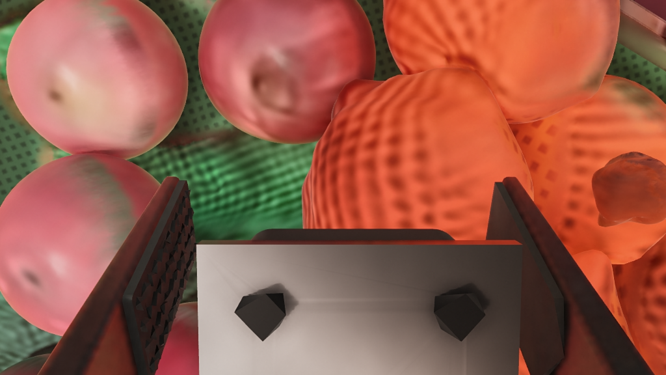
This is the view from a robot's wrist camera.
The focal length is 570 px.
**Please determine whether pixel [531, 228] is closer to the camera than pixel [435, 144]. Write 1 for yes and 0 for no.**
1

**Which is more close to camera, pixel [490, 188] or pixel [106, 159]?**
pixel [490, 188]

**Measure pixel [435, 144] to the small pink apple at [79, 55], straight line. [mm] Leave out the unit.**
150

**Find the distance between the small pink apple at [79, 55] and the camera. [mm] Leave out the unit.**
237

